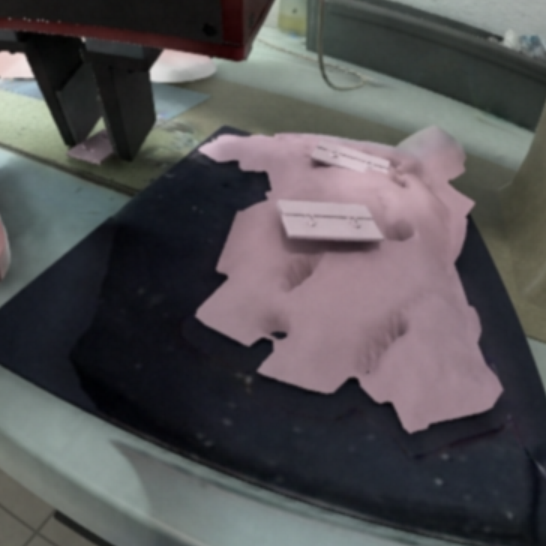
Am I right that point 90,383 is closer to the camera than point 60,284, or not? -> Yes.
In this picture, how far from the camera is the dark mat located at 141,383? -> About 11.3 centimetres.
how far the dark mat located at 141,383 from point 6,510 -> About 83.6 centimetres.
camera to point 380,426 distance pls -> About 11.7 centimetres.
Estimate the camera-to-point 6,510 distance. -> About 69.3 centimetres.
